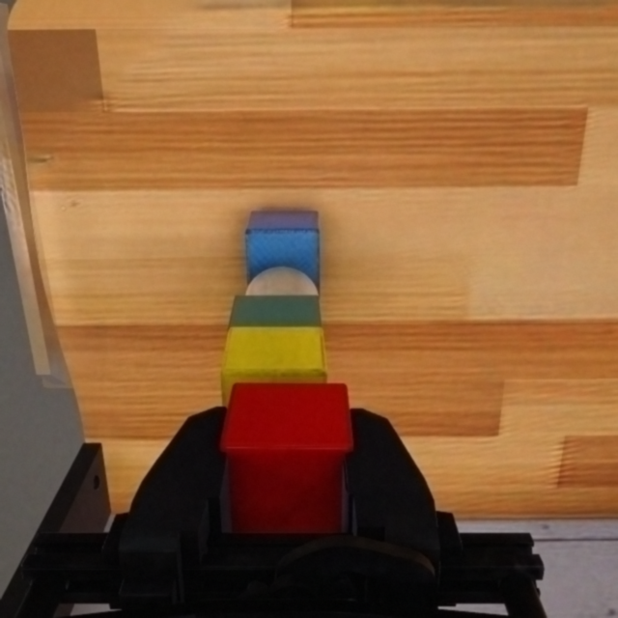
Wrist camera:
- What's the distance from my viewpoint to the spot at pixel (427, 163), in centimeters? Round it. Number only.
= 28
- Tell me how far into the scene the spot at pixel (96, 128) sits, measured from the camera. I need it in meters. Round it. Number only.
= 0.28
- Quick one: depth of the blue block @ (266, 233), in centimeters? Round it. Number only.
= 27
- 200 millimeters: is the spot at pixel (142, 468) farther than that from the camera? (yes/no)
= Yes
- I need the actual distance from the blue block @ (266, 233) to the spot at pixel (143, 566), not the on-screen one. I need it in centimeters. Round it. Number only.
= 16
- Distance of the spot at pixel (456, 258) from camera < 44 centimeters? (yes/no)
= Yes
